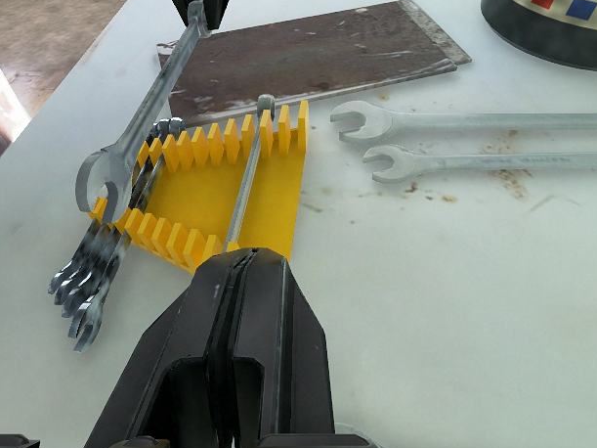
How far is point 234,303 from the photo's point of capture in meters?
0.073

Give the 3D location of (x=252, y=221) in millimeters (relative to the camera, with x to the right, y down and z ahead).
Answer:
(-23, -1, 185)

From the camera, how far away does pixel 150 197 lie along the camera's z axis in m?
0.189

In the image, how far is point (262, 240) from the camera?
178 mm

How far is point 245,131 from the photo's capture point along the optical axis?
0.195 meters

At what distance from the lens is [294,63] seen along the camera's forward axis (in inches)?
10.14

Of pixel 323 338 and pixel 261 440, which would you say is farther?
pixel 323 338

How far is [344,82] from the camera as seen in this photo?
243mm

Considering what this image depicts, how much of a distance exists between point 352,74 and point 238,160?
0.333 ft

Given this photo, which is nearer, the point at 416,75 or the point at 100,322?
the point at 100,322

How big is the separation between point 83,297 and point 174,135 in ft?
0.325

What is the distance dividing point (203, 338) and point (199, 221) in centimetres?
13.3

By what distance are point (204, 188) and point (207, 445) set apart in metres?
0.150

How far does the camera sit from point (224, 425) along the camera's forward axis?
0.212ft

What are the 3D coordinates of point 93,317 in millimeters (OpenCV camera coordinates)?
(-82, 37, 149)

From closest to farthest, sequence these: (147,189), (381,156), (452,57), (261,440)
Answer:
(261,440), (147,189), (381,156), (452,57)

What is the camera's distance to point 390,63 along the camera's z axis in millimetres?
254

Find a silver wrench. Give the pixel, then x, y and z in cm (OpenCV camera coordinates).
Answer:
(90, 316), at (-8.2, 3.6, 14.6)
